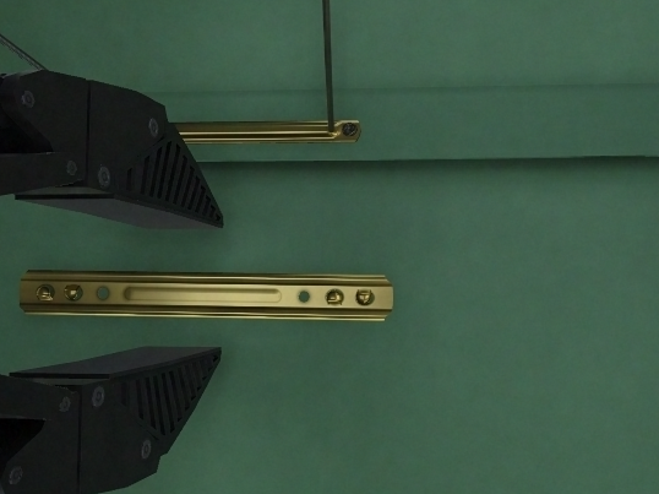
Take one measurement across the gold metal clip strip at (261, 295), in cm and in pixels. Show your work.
Actual span ≈ 14.7 cm
Endpoints: (19, 291), (392, 298)
Apparent span = √((392 - 19)² + (298 - 291)²) = 373 px
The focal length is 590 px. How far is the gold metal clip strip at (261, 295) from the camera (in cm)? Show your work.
Depth = focal length · actual span / apparent span = 590 · 14.7 / 373 = 23.3 cm
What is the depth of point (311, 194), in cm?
22.6
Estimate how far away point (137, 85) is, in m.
0.232
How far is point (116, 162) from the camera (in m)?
0.140
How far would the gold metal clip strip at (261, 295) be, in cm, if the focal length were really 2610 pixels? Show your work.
Depth = focal length · actual span / apparent span = 2610 · 14.7 / 373 = 102.9 cm
